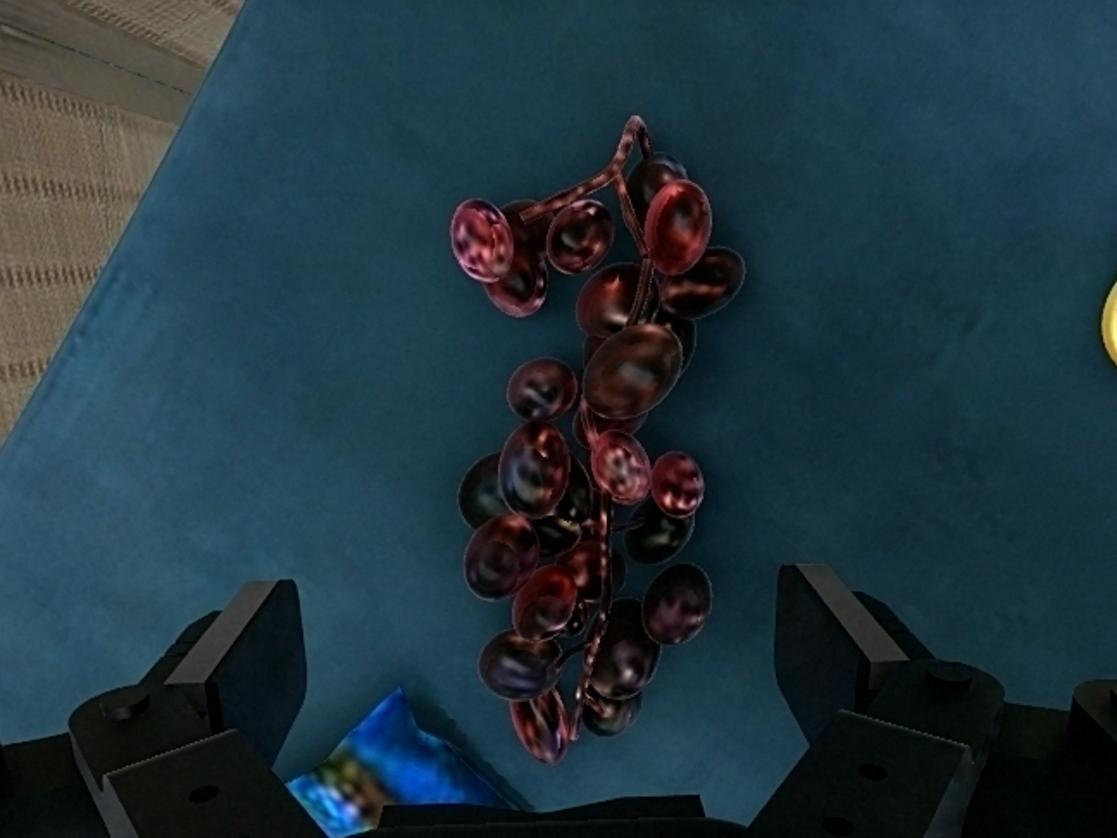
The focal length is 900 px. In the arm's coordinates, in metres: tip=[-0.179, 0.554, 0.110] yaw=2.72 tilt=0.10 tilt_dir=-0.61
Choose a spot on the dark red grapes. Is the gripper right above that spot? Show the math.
Dark red grapes: pixel (630, 307)
Where the gripper would land: (564, 507)
Error right in the picture ≈ 0.015 m
Error up in the picture ≈ 0.046 m
Picture right, in the arm's axes = (cos(yaw), sin(yaw)) = (cos(2.72), sin(2.72)) = (-0.912, 0.409)
Picture up, in the arm's axes = (-sin(yaw), cos(yaw)) = (-0.409, -0.912)
Move = error right × picture right + error up × picture up = 0.015 × (-0.912, 0.409) + 0.046 × (-0.409, -0.912) = (-0.032, -0.036) m
Target = tip + move = (-0.179, 0.554) + (-0.032, -0.036) = (-0.211, 0.518) m
Distance to move = √((-0.032)² + (-0.036)²) = 0.048 m
Lined up (within 0.02 m)? 0.048 ≥ 0.02, so no
